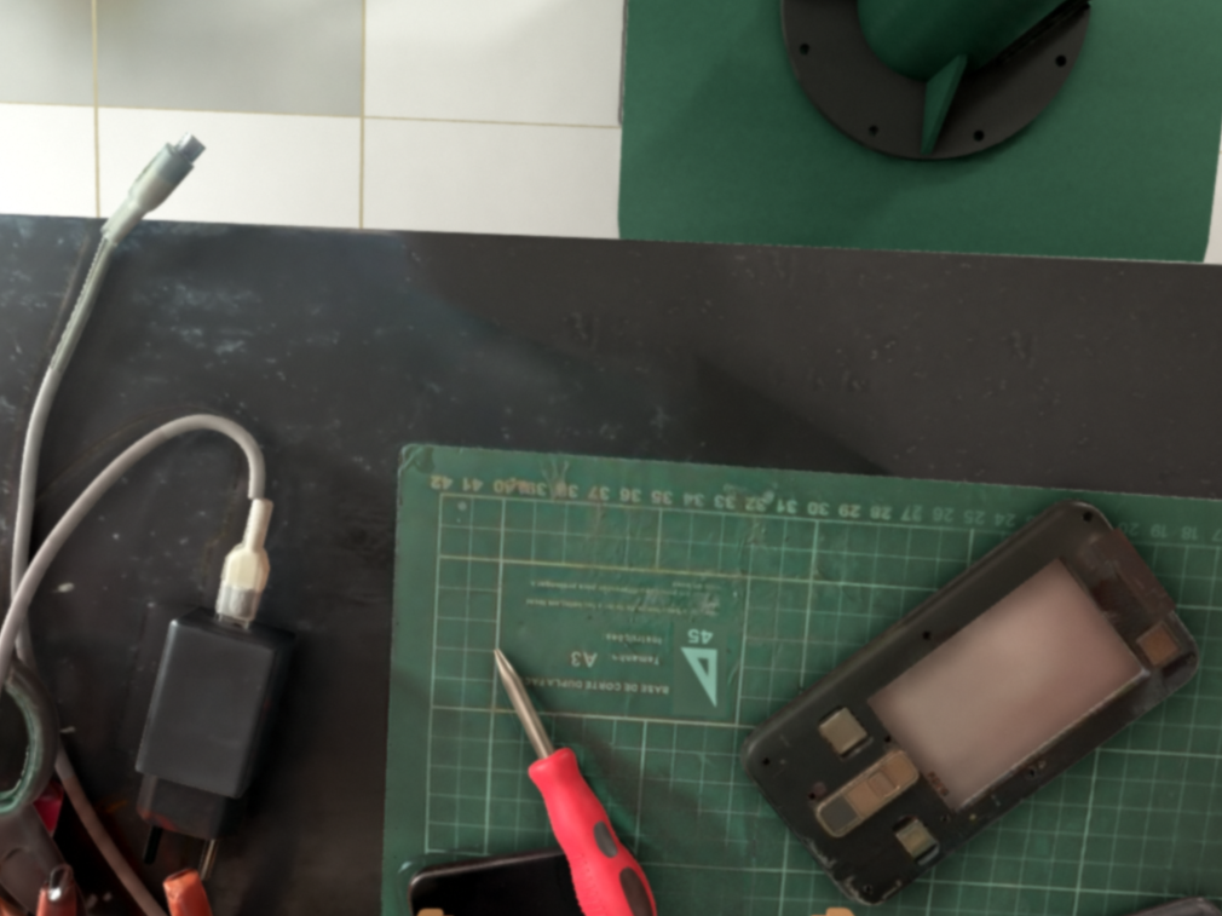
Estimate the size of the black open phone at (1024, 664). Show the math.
Actual span ≈ 14.1 cm
Endpoints: (795, 836), (1150, 570)
Span in the image = sqrt((1150 - 795)^2 + (836 - 570)^2) = 444 px
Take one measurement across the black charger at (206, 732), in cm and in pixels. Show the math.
Actual span ≈ 7.0 cm
Endpoints: (181, 832), (234, 625)
Span in the image = sqrt((234 - 181)^2 + (832 - 625)^2) = 214 px
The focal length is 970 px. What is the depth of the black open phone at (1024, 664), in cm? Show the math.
Depth = focal length * actual span / span in the image = 970 * 14.1 / 444 = 30.8 cm
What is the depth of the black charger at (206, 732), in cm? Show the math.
Depth = focal length * actual span / span in the image = 970 * 7.0 / 214 = 31.7 cm
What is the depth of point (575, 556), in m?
0.315
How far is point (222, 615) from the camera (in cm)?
30.6
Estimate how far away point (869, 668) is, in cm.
31.2
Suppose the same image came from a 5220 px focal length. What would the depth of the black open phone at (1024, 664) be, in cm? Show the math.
Depth = focal length * actual span / span in the image = 5220 * 14.1 / 444 = 165.8 cm
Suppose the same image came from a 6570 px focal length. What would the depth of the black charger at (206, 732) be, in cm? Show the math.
Depth = focal length * actual span / span in the image = 6570 * 7.0 / 214 = 214.9 cm
